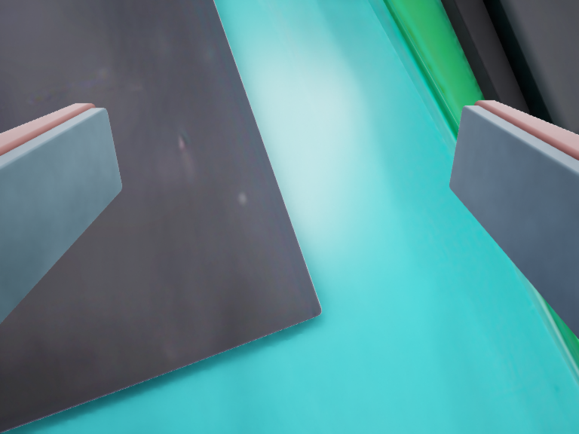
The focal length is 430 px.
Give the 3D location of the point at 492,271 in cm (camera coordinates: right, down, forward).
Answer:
(8.7, 2.4, 18.4)

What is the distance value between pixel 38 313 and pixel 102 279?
32 mm

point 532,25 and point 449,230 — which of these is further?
point 449,230

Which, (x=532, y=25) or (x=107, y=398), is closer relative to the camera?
(x=532, y=25)

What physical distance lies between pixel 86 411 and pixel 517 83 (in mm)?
227

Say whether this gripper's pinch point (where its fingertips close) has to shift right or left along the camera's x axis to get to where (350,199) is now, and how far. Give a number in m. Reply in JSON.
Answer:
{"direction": "right", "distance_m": 0.029}

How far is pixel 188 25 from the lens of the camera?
21.0cm

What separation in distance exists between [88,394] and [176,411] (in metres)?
0.04

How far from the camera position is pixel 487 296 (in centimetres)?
18.2

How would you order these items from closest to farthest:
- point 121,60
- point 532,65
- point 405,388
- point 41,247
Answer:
point 41,247
point 532,65
point 405,388
point 121,60

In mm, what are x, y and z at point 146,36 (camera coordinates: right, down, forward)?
(-71, -89, 212)

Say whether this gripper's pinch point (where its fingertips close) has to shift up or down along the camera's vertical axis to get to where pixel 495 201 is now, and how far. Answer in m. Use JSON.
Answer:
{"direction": "down", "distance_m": 0.019}

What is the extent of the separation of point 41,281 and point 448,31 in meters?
0.21

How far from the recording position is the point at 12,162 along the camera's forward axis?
0.06m

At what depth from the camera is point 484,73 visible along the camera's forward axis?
0.17m

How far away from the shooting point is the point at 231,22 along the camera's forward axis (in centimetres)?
22.1

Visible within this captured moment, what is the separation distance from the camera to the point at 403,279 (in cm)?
18.7

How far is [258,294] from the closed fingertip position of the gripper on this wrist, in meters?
0.09

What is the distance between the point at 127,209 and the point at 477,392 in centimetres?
16.9

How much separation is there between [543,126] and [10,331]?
0.21 m

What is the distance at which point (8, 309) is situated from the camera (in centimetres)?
6.1

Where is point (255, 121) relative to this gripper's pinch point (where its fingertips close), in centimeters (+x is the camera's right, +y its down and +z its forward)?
(-1.5, -2.2, 8.7)

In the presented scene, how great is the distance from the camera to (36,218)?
0.222 feet

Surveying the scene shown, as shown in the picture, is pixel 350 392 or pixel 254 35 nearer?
pixel 350 392

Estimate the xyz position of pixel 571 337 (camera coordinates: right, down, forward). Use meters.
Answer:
(0.107, 0.046, 0.162)

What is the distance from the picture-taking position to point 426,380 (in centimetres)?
17.7

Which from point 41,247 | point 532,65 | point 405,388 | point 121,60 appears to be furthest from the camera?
point 121,60
